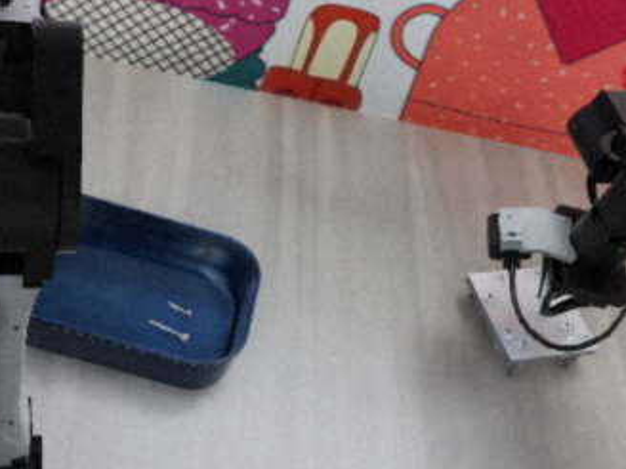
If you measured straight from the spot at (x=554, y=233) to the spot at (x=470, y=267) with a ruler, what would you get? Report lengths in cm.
21.6 cm

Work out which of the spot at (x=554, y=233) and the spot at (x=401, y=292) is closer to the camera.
The spot at (x=554, y=233)

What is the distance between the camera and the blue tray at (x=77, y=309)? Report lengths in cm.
92.8 cm

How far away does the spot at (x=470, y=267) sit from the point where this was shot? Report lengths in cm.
112.0 cm

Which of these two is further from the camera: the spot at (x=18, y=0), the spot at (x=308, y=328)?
The spot at (x=308, y=328)

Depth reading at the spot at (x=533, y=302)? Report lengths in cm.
105.6 cm

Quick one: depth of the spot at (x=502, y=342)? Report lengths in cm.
100.6 cm

